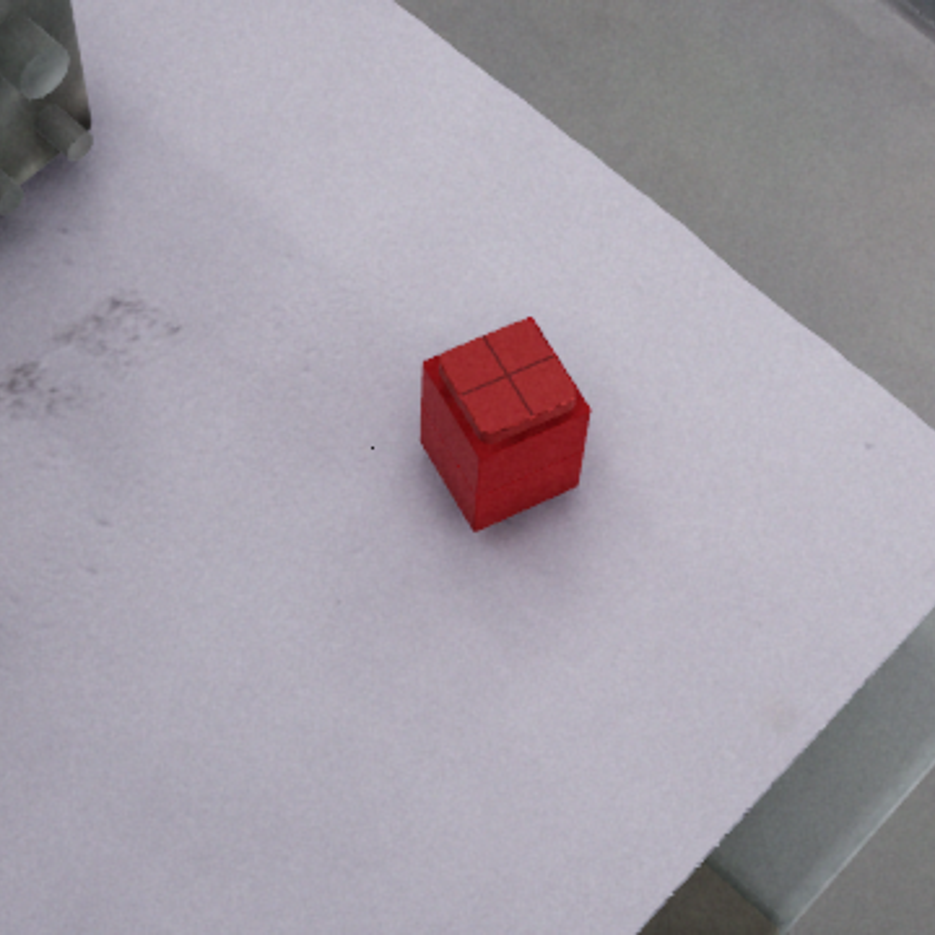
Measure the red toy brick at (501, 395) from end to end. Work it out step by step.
Physical span ≈ 3.6 cm
Opposite edges: (475, 338), (535, 469)
Apparent span = √((535 − 475)² + (469 − 338)²) = 144 px
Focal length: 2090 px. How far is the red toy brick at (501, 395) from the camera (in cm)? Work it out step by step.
Distance = focal length × physical span / apparent span = 2090 × 3.6 / 144 = 52.2 cm
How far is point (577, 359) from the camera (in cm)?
56.6
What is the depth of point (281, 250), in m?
0.574
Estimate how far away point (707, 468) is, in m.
0.553
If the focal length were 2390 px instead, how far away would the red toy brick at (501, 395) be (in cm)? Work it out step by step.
Distance = focal length × physical span / apparent span = 2390 × 3.6 / 144 = 59.8 cm
